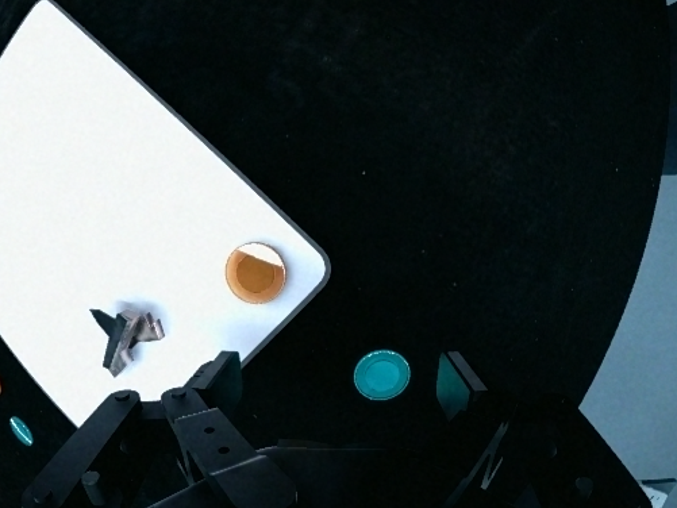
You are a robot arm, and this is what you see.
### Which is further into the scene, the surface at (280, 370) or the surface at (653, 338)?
The surface at (653, 338).

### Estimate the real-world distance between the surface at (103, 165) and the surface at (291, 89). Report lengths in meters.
About 0.115 metres.

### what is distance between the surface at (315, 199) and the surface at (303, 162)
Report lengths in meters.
About 0.019 metres.

